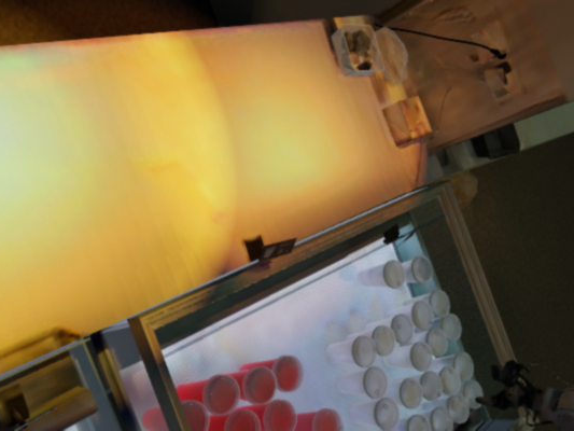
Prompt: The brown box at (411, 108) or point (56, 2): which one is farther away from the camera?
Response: Point (56, 2).

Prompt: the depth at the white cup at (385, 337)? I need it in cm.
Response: 180 centimeters.

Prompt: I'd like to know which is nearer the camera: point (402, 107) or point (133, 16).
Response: Point (402, 107).

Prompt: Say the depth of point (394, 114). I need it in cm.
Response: 177 centimeters.

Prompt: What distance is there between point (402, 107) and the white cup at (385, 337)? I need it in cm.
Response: 69 centimeters.

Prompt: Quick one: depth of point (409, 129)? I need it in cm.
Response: 174 centimeters.

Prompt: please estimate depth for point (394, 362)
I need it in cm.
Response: 194 centimeters.

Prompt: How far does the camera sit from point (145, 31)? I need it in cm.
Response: 239 centimeters.

